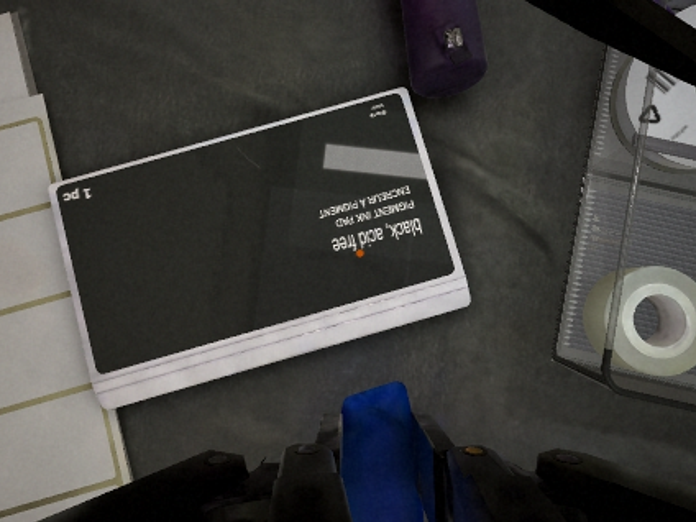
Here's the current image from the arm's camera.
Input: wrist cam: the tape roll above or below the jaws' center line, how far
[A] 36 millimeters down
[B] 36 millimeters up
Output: B
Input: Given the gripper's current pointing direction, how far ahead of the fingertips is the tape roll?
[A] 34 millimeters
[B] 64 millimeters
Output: B
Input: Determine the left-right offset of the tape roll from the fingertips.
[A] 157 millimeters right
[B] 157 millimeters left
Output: A
